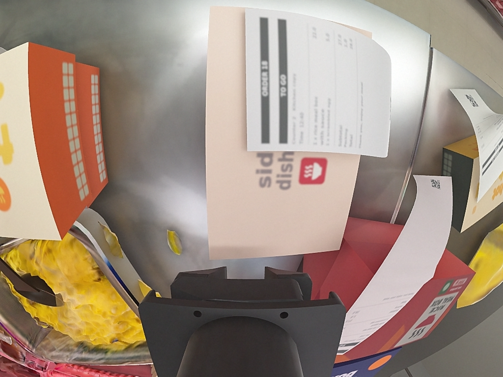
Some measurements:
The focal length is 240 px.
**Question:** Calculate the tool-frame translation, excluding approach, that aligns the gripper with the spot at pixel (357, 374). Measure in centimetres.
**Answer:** 15.6 cm to the right, 19.4 cm down.

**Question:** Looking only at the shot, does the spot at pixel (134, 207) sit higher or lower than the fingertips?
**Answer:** Higher.

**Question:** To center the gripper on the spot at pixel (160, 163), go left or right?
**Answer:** Left.

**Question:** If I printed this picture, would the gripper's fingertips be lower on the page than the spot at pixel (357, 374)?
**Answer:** No.

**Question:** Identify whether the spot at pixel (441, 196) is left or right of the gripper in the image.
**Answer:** Right.

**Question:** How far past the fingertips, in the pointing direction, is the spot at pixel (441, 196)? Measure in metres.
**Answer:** 0.007 m.

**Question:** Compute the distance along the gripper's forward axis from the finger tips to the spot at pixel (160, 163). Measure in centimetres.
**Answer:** 1.4 cm.

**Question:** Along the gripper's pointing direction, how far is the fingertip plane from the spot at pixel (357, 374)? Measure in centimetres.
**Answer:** 2.5 cm.

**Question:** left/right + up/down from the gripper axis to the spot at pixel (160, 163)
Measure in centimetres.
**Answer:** 7.6 cm to the left, 9.6 cm up.

